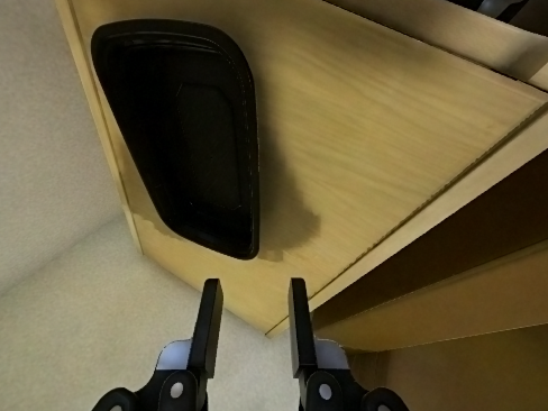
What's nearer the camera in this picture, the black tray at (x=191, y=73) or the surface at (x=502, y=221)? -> The black tray at (x=191, y=73).
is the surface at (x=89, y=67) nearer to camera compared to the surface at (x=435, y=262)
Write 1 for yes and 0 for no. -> 1
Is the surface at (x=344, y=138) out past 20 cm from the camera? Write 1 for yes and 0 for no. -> 0
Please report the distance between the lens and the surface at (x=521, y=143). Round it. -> Approximately 13 cm.
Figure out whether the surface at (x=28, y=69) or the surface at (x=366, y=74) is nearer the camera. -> The surface at (x=366, y=74).
